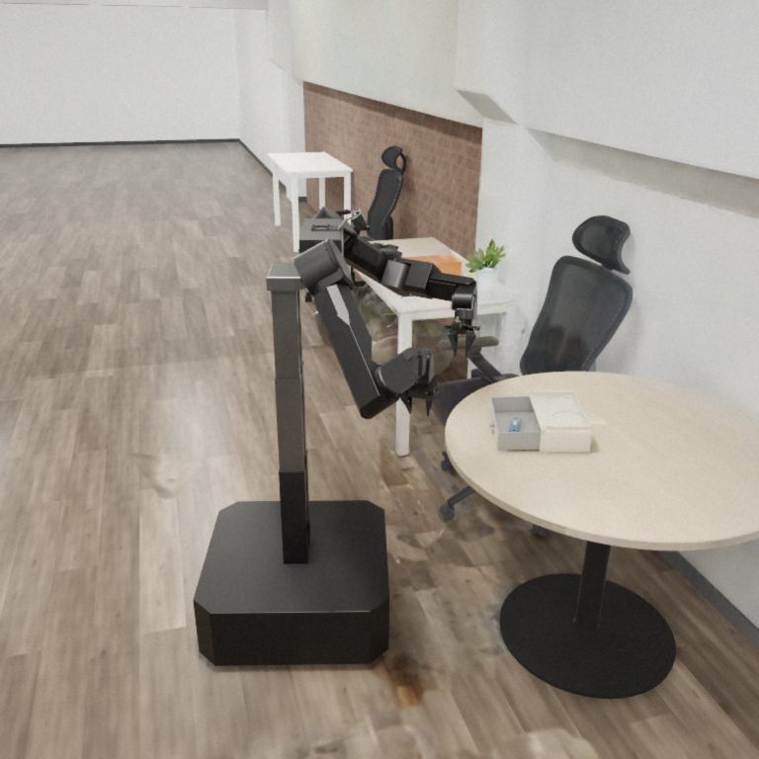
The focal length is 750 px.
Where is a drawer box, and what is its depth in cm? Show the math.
Pixel: (557, 433)
Endpoints: (492, 421), (588, 421)
Span in the image = 588 − 492 = 96 px
True span ≈ 27.8 cm
Depth = focal length × true span ÷ span in the image = 750 × 27.8 ÷ 96 = 217.2 cm
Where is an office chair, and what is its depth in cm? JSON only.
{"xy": [575, 346], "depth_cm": 305.8}
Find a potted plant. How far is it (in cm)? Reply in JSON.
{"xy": [485, 279], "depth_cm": 345.4}
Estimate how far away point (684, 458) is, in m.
2.141
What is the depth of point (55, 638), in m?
2.491
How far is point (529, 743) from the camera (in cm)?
213.6
